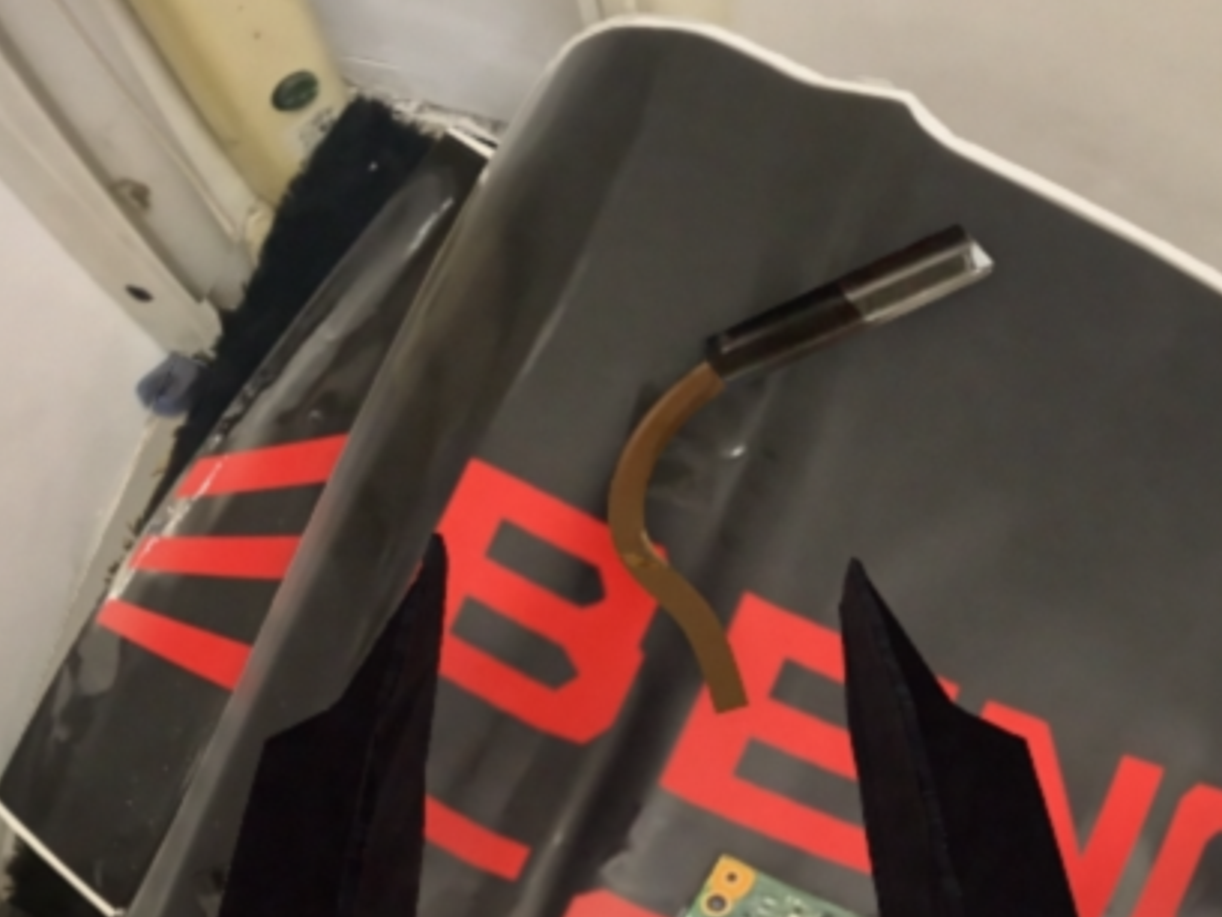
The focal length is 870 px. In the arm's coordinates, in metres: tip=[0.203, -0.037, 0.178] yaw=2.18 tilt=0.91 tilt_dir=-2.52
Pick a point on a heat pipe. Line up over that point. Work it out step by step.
Heat pipe: at (825, 325)
Where the gripper would land: (638, 605)
Offset right in the picture ≈ 0.047 m
Offset up in the picture ≈ 0.067 m
Picture right, in the arm's axes = (cos(yaw), sin(yaw)) = (cos(2.18), sin(2.18)) = (-0.572, 0.820)
Picture up, in the arm's axes = (-sin(yaw), cos(yaw)) = (-0.820, -0.572)
Move = offset right * picture right + offset up * picture up = 0.047 * (-0.572, 0.820) + 0.067 * (-0.820, -0.572) = (-0.082, 0.000) m
Goal = tip + move = (0.203, -0.037) + (-0.082, 0.000) = (0.121, -0.037) m
Length of the move = sqrt((-0.082)^2 + 0.000^2) = 0.082 m
Lined up already (within 0.02 m)? 0.082 >= 0.02, so no
